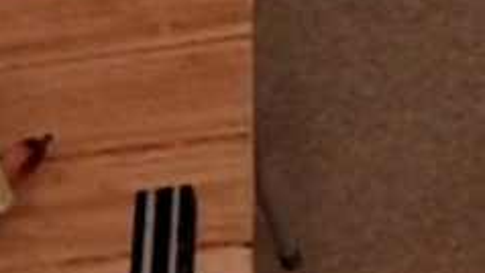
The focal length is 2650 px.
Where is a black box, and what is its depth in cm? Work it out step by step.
Position in the image: (155, 212)
Edges: (132, 257), (195, 260)
Apparent span = √((195 − 132)² + (260 − 257)²) = 63 px
Physical span ≈ 5.9 cm
Distance = focal length × physical span ÷ apparent span = 2650 × 5.9 ÷ 63 = 248.2 cm
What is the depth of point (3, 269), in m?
2.576
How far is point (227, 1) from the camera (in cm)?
280.2
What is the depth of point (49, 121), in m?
2.726
